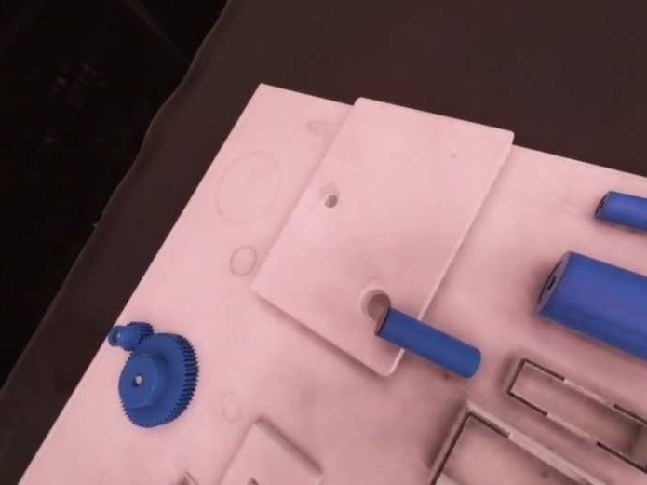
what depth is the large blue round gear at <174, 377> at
0.198 m
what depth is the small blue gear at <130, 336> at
0.222 m
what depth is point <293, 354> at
0.177 m
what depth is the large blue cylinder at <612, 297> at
0.093 m
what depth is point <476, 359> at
0.119 m
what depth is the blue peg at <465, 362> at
0.119 m
